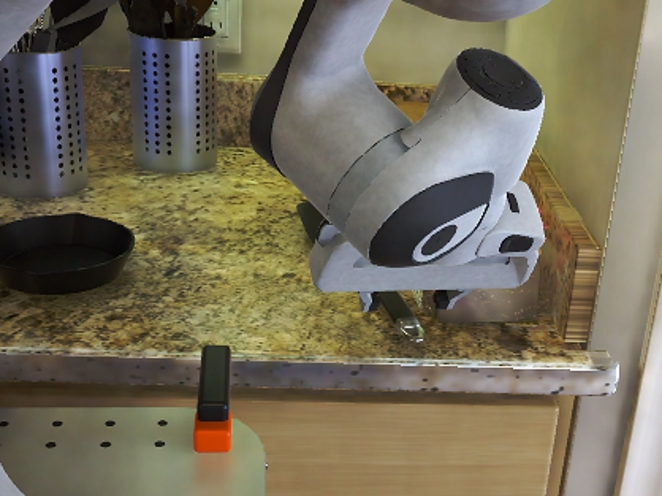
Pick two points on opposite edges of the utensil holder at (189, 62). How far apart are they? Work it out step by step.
Physical size ~ 12.3 cm
Edges: (130, 96), (216, 96)
Size in pixels = 216 - 130 = 86 px
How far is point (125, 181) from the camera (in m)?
1.360
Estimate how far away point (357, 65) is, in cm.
75.7
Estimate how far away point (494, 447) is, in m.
1.050
